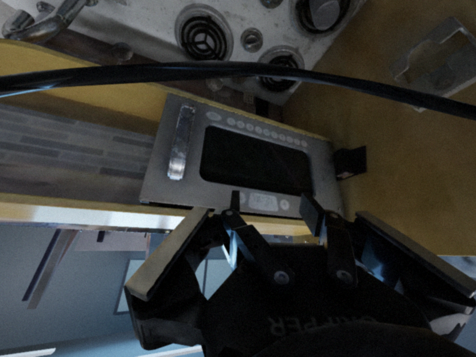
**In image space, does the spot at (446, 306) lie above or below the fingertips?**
In the picture, the spot at (446, 306) is below the fingertips.

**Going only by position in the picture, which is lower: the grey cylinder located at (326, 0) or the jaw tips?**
The jaw tips are lower in the picture.

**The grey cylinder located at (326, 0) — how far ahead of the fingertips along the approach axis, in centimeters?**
Roughly 21.4 cm ahead of the tips.

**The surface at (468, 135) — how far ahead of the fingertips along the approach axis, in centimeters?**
Roughly 3.1 cm ahead of the tips.

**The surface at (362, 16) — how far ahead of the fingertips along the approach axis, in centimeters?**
Roughly 27.8 cm ahead of the tips.

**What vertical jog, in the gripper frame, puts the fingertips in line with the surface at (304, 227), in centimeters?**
The TCP, moving up or down in the tool frame to center on the surface at (304, 227), needs to go 9.6 cm down.

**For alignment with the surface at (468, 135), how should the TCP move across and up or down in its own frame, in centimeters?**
In the gripper's own frame, pointing the fingers straight at the surface at (468, 135) calls for a shift of 21.9 cm right and 5.3 cm up.

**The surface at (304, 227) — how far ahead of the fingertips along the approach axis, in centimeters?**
Roughly 7.8 cm ahead of the tips.

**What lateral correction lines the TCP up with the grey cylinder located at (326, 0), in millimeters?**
118 mm right.

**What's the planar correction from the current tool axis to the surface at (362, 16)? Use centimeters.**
The gripper should go 21.9 cm right and 25.5 cm up.

